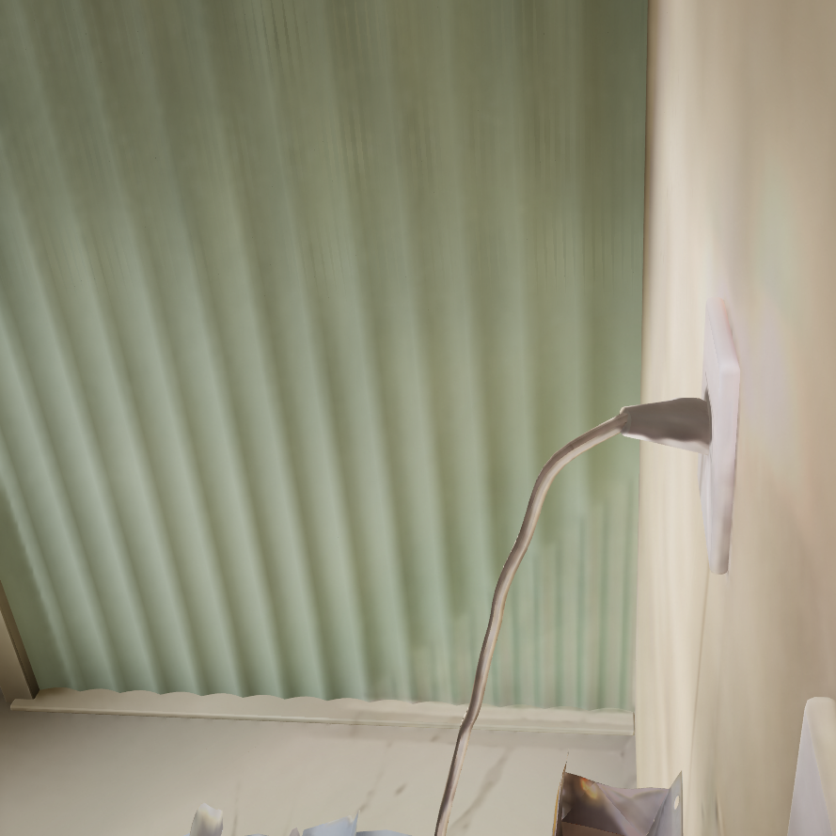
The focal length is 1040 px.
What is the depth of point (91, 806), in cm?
175.6
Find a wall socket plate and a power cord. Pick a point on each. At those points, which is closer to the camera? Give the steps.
Wall socket plate: at (720, 345), depth ~ 43.5 cm
Power cord: at (608, 427), depth ~ 47.9 cm
Compare the depths: 43.5 < 47.9
Closer to the camera: wall socket plate
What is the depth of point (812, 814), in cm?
23.5
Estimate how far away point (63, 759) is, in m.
1.846
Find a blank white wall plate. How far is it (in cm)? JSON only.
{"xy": [822, 798], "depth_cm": 22.5}
